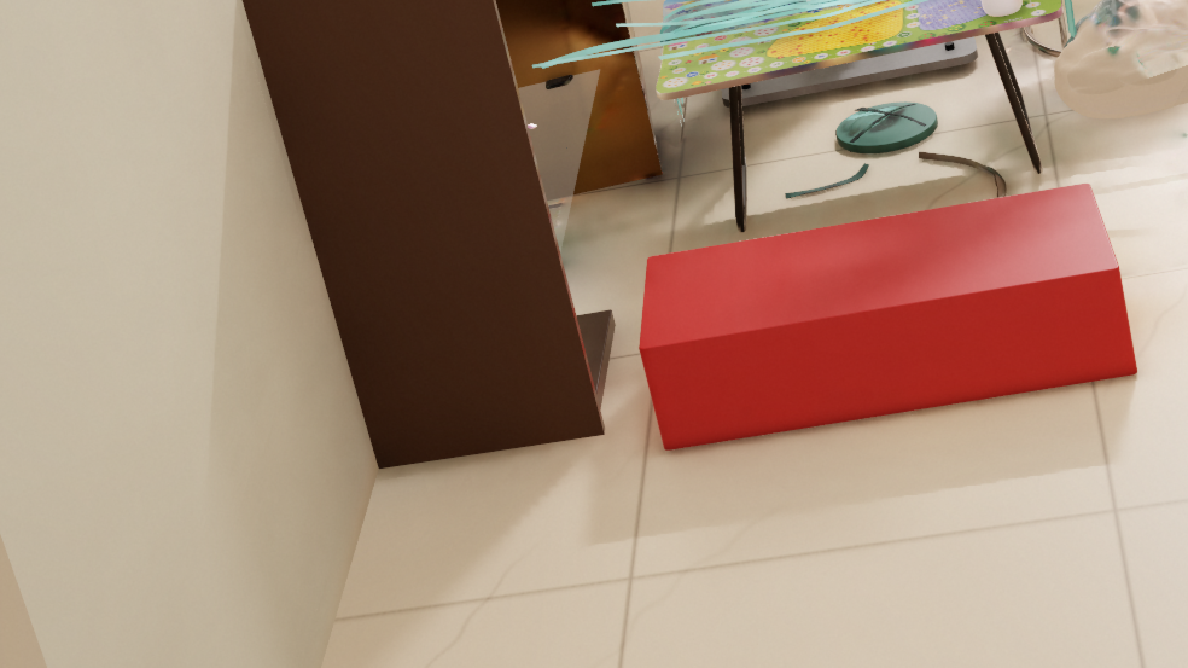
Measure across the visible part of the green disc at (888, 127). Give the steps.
Actual span ≈ 16.7 cm
Endpoints: (836, 136), (937, 119)
Span in the image = √((937 - 836)² + (136 - 119)²) = 102 px
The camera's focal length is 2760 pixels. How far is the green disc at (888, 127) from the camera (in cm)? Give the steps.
Depth = focal length · actual span / span in the image = 2760 · 16.7 / 102 = 451.9 cm
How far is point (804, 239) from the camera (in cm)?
390.8
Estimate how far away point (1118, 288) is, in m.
3.613
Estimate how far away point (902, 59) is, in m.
4.759
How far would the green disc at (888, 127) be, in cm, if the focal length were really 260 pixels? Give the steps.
Depth = focal length · actual span / span in the image = 260 · 16.7 / 102 = 42.6 cm
